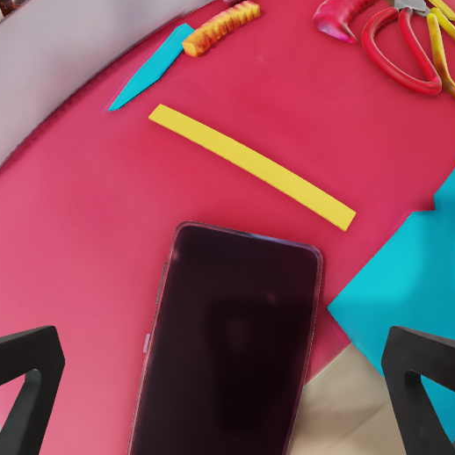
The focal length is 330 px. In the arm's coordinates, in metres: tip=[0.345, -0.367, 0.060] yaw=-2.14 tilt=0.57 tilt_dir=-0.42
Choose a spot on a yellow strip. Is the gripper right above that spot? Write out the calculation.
Yellow strip: at (299, 192)
Where the gripper would land: (237, 341)
Error right in the picture ≈ 0.035 m
Error up in the picture ≈ 0.079 m
Picture right, in the arm's axes = (cos(yaw), sin(yaw)) = (cos(-2.14), sin(-2.14)) = (-0.539, -0.842)
Picture up, in the arm's axes = (-sin(yaw), cos(yaw)) = (0.842, -0.539)
Move = error right × picture right + error up × picture up = 0.035 × (-0.539, -0.842) + 0.079 × (0.842, -0.539) = (0.048, -0.072) m
New position = tip + move = (0.345, -0.367) + (0.048, -0.072) = (0.393, -0.439) m
Distance to move = √(0.048² + (-0.072)²) = 0.087 m
Lined up (within 0.02 m)? 0.087 ≥ 0.02, so no
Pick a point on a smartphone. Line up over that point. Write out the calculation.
Smartphone: at (249, 284)
Where the gripper would land: (237, 341)
Error right in the picture ≈ 0.006 m
Error up in the picture ≈ 0.029 m
Picture right, in the arm's axes = (cos(yaw), sin(yaw)) = (cos(-2.14), sin(-2.14)) = (-0.539, -0.842)
Picture up, in the arm's axes = (-sin(yaw), cos(yaw)) = (0.842, -0.539)
Move = error right × picture right + error up × picture up = 0.006 × (-0.539, -0.842) + 0.029 × (0.842, -0.539) = (0.021, -0.021) m
New position = tip + move = (0.345, -0.367) + (0.021, -0.021) = (0.366, -0.388) m
Distance to move = √(0.021² + (-0.021)²) = 0.030 m
Already lined up (within 0.02 m)? 0.030 ≥ 0.02, so no
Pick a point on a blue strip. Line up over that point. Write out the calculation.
Blue strip: at (172, 45)
Where the gripper would land: (237, 341)
Error right in the picture ≈ -0.047 m
Error up in the picture ≈ 0.206 m
Picture right, in the arm's axes = (cos(yaw), sin(yaw)) = (cos(-2.14), sin(-2.14)) = (-0.539, -0.842)
Picture up, in the arm's axes = (-sin(yaw), cos(yaw)) = (0.842, -0.539)
Move = error right × picture right + error up × picture up = -0.047 × (-0.539, -0.842) + 0.206 × (0.842, -0.539) = (0.199, -0.071) m
New position = tip + move = (0.345, -0.367) + (0.199, -0.071) = (0.544, -0.438) m
Distance to move = √(0.199² + (-0.071)²) = 0.211 m
Already lined up (within 0.02 m)? 0.211 ≥ 0.02, so no
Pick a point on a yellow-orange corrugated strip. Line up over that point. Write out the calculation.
Yellow-orange corrugated strip: at (225, 21)
Where the gripper would land: (237, 341)
Error right in the picture ≈ -0.006 m
Error up in the picture ≈ 0.218 m
Picture right, in the arm's axes = (cos(yaw), sin(yaw)) = (cos(-2.14), sin(-2.14)) = (-0.539, -0.842)
Picture up, in the arm's axes = (-sin(yaw), cos(yaw)) = (0.842, -0.539)
Move = error right × picture right + error up × picture up = -0.006 × (-0.539, -0.842) + 0.218 × (0.842, -0.539) = (0.187, -0.112) m
New position = tip + move = (0.345, -0.367) + (0.187, -0.112) = (0.532, -0.479) m
Distance to move = √(0.187² + (-0.112)²) = 0.218 m
Already lined up (within 0.02 m)? 0.218 ≥ 0.02, so no
